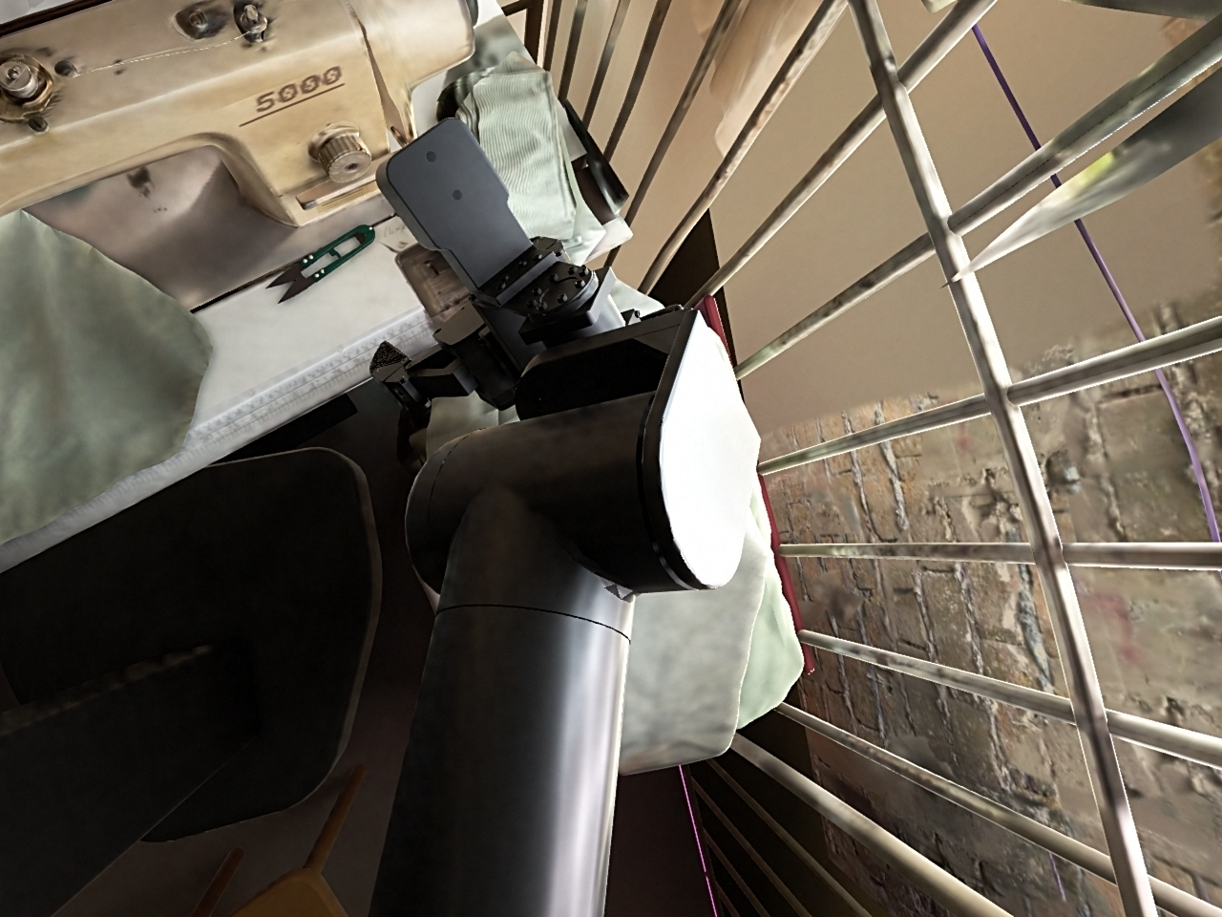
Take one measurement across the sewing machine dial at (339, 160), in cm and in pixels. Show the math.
True span ≈ 4.5 cm
Edges: (324, 170), (365, 146)
Apparent span = √((365 - 324)² + (170 - 146)²) = 48 px
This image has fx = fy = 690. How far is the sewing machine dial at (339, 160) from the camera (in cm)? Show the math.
Distance from the camera = focal length · true span / apparent span = 690 · 4.5 / 48 = 64.7 cm
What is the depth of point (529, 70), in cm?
75.2
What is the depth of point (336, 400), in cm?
138.7
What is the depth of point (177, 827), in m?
1.09
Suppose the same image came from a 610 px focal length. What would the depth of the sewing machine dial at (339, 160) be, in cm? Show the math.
Distance from the camera = focal length · true span / apparent span = 610 · 4.5 / 48 = 57.2 cm
